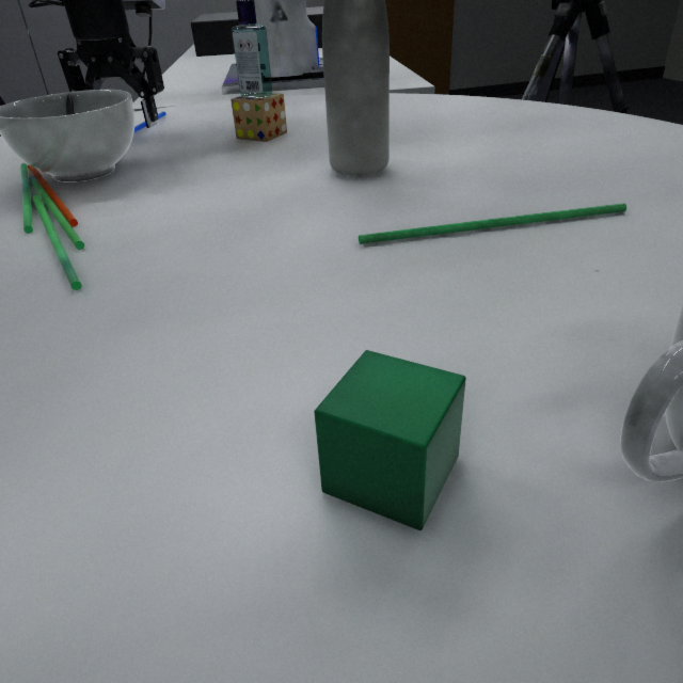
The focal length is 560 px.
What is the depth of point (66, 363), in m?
0.35
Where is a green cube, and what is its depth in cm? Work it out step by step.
Position in the image: (410, 408)
Edge pixels: (357, 506), (414, 362)
Apparent span = sqrt((414 - 357)^2 + (506 - 362)^2) = 155 px
Physical span ≈ 6.8 cm
Distance from the camera = focal length * physical span / apparent span = 560 * 6.8 / 155 = 24.6 cm
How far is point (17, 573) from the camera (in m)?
0.23
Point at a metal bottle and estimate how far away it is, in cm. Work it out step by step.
Position in the image: (354, 46)
Edge pixels: (324, 88), (389, 88)
Apparent span = 389 - 324 = 65 px
Physical span ≈ 6.9 cm
Distance from the camera = focal length * physical span / apparent span = 560 * 6.9 / 65 = 59.4 cm
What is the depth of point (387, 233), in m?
0.48
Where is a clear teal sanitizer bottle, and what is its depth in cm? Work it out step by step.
Position in the image: (250, 41)
Edge pixels: (235, 62), (268, 59)
Apparent span = sqrt((268 - 235)^2 + (62 - 59)^2) = 33 px
Physical span ≈ 4.6 cm
Distance from the camera = focal length * physical span / apparent span = 560 * 4.6 / 33 = 78.1 cm
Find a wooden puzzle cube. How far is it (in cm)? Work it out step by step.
Position in the image: (267, 123)
Edge pixels: (233, 120), (285, 115)
Apparent span = sqrt((285 - 233)^2 + (120 - 115)^2) = 52 px
Physical span ≈ 7.4 cm
Distance from the camera = focal length * physical span / apparent span = 560 * 7.4 / 52 = 79.7 cm
